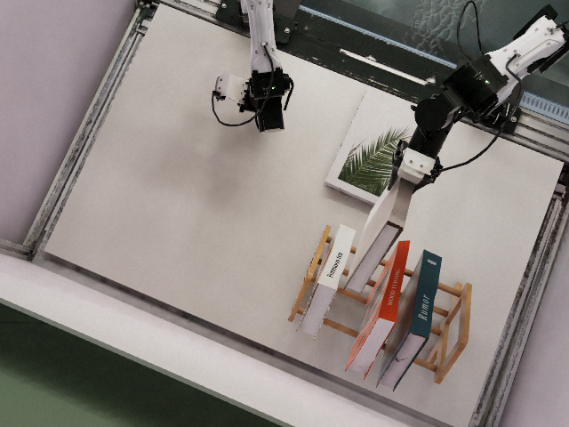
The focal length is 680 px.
Prompt: Please tell me the depth of the white book @ column 334, row 257 as seen from the camera. (Unit: feet)
Response: 4.8 ft

Prompt: Distance of the orange book @ column 389, row 280 from the lens? (Unit: feet)
Response: 4.6 ft

Prompt: i need the depth for the teal book @ column 410, row 318
(Unit: feet)
Response: 4.5 ft

Prompt: Pixel column 440, row 358 from the wooden shelf @ column 458, row 294, distance? (Unit: feet)
Response: 0.5 ft

